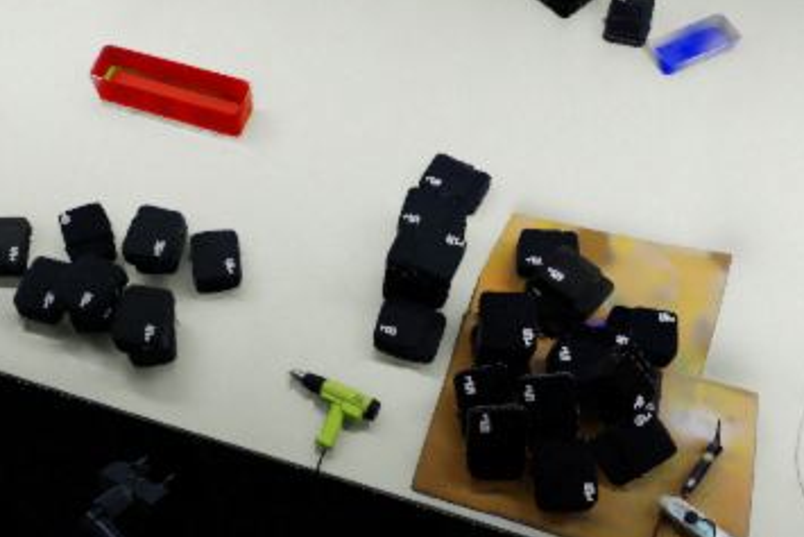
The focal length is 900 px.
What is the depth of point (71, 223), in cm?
261.5
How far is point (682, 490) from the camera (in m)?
2.212
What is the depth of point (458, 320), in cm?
246.9
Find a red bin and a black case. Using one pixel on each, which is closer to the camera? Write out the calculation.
Red bin: at (146, 82), depth ≈ 289.9 cm
Black case: at (408, 325), depth ≈ 239.6 cm
Depths: 239.6 < 289.9
Closer: black case
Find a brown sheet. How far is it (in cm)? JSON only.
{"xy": [619, 535], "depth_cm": 219.4}
